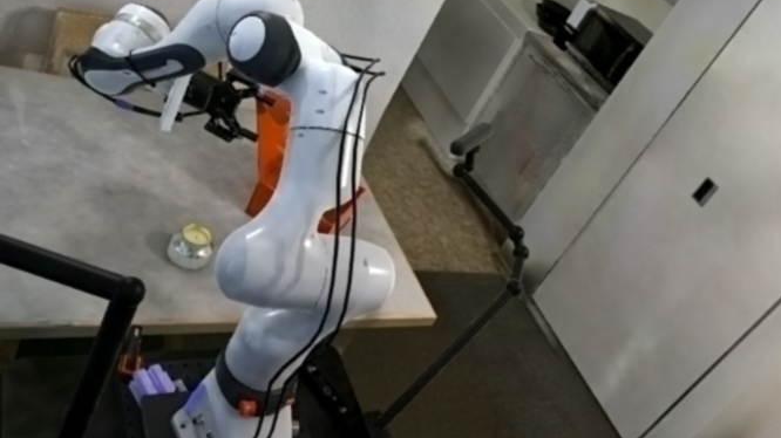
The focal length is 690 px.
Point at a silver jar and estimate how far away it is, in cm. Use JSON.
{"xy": [194, 248], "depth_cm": 134.6}
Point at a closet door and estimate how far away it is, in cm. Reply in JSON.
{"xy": [654, 321], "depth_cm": 272.7}
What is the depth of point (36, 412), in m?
1.030
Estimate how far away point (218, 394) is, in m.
1.018
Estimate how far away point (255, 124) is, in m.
1.891
